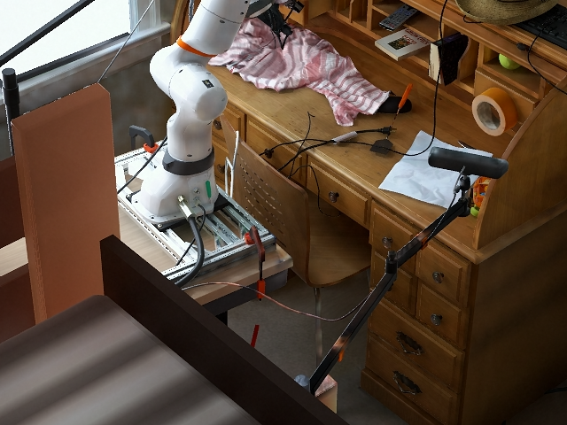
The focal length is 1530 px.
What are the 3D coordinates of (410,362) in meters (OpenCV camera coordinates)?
(0.349, 0.412, 4.205)

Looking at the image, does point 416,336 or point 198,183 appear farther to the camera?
point 416,336

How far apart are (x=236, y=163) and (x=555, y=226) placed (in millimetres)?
888

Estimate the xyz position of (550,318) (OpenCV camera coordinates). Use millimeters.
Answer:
(738, 293, 4232)

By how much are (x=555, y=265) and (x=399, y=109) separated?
23.78 inches

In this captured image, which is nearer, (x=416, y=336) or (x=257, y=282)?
(x=257, y=282)

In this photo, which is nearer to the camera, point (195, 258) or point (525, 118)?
point (195, 258)

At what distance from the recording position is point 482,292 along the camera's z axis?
3.91 m

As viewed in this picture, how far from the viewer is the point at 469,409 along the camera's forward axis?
13.649 feet

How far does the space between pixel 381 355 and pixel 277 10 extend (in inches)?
39.47

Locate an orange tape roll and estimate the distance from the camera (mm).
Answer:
(500, 96), 3952 mm

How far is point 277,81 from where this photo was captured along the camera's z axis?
435.6 centimetres

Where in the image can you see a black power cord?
(343,138)

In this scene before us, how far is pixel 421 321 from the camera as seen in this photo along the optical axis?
410.8 cm

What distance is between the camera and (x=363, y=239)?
14.493ft

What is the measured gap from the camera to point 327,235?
4.43 metres

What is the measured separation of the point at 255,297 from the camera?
12.377ft

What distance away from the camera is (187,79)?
3.63m

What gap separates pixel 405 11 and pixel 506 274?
0.80 m
